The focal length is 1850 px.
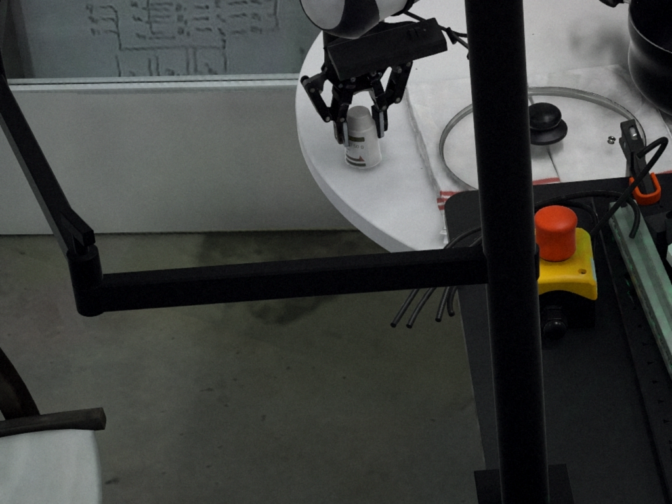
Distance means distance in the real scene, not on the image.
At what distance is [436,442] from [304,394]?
243 millimetres

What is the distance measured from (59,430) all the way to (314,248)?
1.00 meters

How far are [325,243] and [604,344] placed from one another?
1.66 m

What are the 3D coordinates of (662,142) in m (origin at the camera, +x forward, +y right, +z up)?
(1.680, 0.297, 0.099)

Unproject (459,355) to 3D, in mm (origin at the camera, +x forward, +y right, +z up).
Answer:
(3000, 200, -168)

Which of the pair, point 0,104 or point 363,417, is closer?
point 0,104

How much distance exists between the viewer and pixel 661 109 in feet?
7.37

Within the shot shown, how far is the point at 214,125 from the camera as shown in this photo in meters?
3.19

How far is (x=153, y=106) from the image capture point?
10.425 feet

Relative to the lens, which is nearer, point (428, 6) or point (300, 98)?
point (300, 98)

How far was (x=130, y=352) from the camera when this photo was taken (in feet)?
10.09

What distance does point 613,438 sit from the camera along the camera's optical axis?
153.8 cm

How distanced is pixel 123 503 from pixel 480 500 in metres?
1.39

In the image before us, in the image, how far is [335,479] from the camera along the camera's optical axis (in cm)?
279.3

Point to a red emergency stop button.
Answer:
(562, 219)

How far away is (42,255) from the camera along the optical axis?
3310mm

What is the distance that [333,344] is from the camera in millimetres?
3047

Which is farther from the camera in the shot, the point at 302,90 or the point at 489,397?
the point at 302,90
